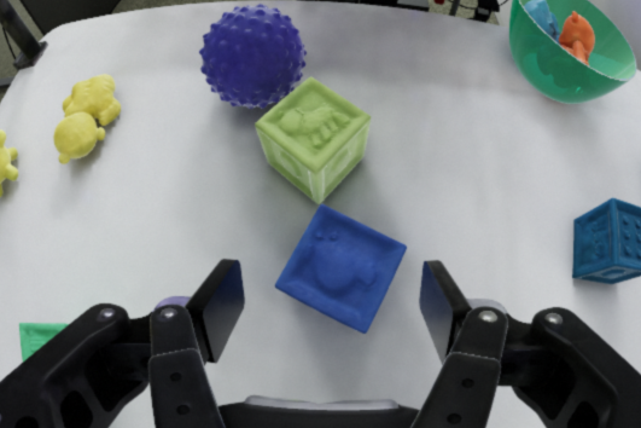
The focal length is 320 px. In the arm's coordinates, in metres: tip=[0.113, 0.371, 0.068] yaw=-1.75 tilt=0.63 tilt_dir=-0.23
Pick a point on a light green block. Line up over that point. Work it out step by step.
Light green block: pixel (314, 151)
Where the gripper would land: (330, 283)
Error right in the picture ≈ -0.010 m
Error up in the picture ≈ 0.078 m
Picture right, in the arm's axes = (cos(yaw), sin(yaw)) = (cos(-1.75), sin(-1.75)) = (-0.178, -0.984)
Picture up, in the arm's axes = (-sin(yaw), cos(yaw)) = (0.984, -0.178)
Move = error right × picture right + error up × picture up = -0.010 × (-0.178, -0.984) + 0.078 × (0.984, -0.178) = (0.079, -0.004) m
Target = tip + move = (0.113, 0.371) + (0.079, -0.004) = (0.192, 0.367) m
Length of the move = √(0.079² + (-0.004)²) = 0.079 m
Already lined up (within 0.02 m)? 0.079 ≥ 0.02, so no
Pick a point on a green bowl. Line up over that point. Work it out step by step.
Green bowl: pixel (526, 45)
Where the gripper would land: (330, 283)
Error right in the picture ≈ 0.177 m
Error up in the picture ≈ 0.193 m
Picture right, in the arm's axes = (cos(yaw), sin(yaw)) = (cos(-1.75), sin(-1.75)) = (-0.178, -0.984)
Picture up, in the arm's axes = (-sin(yaw), cos(yaw)) = (0.984, -0.178)
Move = error right × picture right + error up × picture up = 0.177 × (-0.178, -0.984) + 0.193 × (0.984, -0.178) = (0.158, -0.209) m
Target = tip + move = (0.113, 0.371) + (0.158, -0.209) = (0.271, 0.162) m
Length of the move = √(0.158² + (-0.209)²) = 0.262 m
Already lined up (within 0.02 m)? 0.262 ≥ 0.02, so no
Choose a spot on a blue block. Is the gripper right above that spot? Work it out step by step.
Blue block: pixel (602, 254)
Where the gripper would land: (330, 283)
Error right in the picture ≈ 0.203 m
Error up in the picture ≈ 0.004 m
Picture right, in the arm's axes = (cos(yaw), sin(yaw)) = (cos(-1.75), sin(-1.75)) = (-0.178, -0.984)
Picture up, in the arm's axes = (-sin(yaw), cos(yaw)) = (0.984, -0.178)
Move = error right × picture right + error up × picture up = 0.203 × (-0.178, -0.984) + 0.004 × (0.984, -0.178) = (-0.032, -0.200) m
Target = tip + move = (0.113, 0.371) + (-0.032, -0.200) = (0.081, 0.171) m
Length of the move = √((-0.032)² + (-0.200)²) = 0.203 m
Lined up (within 0.02 m)? 0.203 ≥ 0.02, so no
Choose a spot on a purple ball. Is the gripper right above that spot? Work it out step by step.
Purple ball: pixel (249, 46)
Where the gripper would land: (330, 283)
Error right in the picture ≈ -0.057 m
Error up in the picture ≈ 0.148 m
Picture right, in the arm's axes = (cos(yaw), sin(yaw)) = (cos(-1.75), sin(-1.75)) = (-0.178, -0.984)
Picture up, in the arm's axes = (-sin(yaw), cos(yaw)) = (0.984, -0.178)
Move = error right × picture right + error up × picture up = -0.057 × (-0.178, -0.984) + 0.148 × (0.984, -0.178) = (0.156, 0.030) m
Target = tip + move = (0.113, 0.371) + (0.156, 0.030) = (0.269, 0.401) m
Length of the move = √(0.156² + 0.030²) = 0.159 m
Lined up (within 0.02 m)? 0.159 ≥ 0.02, so no
